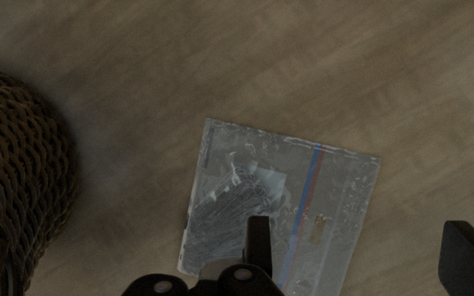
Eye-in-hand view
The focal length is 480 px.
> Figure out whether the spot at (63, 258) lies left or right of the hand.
Left.
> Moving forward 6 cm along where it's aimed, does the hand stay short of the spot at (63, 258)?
yes
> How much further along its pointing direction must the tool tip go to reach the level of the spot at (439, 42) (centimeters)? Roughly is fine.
Looks like 10 cm.
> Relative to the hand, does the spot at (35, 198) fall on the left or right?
I'm going with left.
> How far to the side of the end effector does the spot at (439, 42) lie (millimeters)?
Best guess: 58 mm to the right.
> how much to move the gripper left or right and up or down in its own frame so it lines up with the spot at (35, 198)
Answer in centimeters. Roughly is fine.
It's 14 cm to the left and 1 cm down in the gripper's frame.
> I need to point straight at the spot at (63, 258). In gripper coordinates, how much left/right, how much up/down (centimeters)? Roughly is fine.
To line the gripper up with the spot at (63, 258) in its own frame, it should move 15 cm to the left and 8 cm down.
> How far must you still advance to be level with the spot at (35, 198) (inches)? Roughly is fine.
2 in or so.
